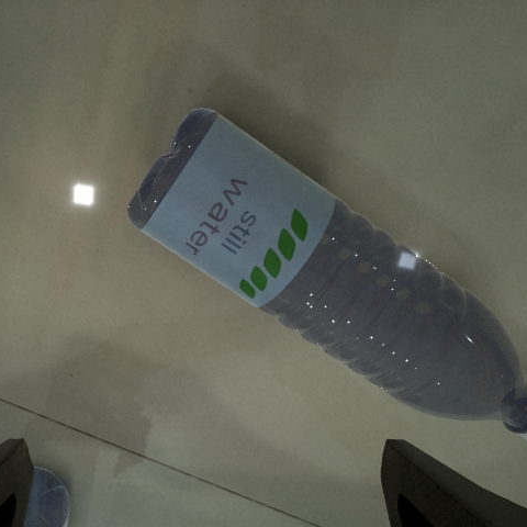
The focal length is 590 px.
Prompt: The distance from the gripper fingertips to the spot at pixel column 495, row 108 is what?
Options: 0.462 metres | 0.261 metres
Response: 0.261 metres

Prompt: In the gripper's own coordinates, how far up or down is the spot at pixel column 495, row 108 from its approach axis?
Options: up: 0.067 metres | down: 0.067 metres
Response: up: 0.067 metres

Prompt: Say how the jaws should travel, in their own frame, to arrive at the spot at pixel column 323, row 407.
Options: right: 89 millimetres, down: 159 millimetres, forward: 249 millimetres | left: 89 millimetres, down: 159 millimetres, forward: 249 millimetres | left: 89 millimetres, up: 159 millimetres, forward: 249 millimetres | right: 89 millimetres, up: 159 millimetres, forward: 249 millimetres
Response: right: 89 millimetres, down: 159 millimetres, forward: 249 millimetres

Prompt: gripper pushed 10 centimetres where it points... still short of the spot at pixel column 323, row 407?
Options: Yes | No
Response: Yes

